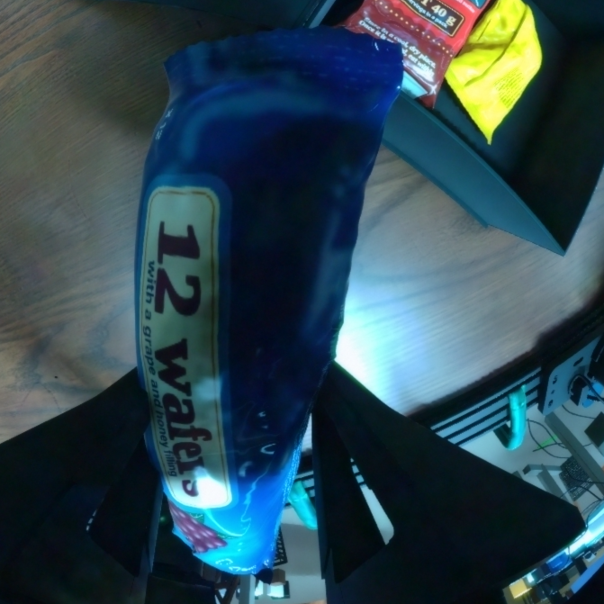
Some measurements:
**Which one is closer up, the yellow snack wrapper at pixel (490, 72) or the blue wafer pack?**
The blue wafer pack

**open gripper how much for the blue wafer pack (cm)?**
Approx. 4.3 centimeters

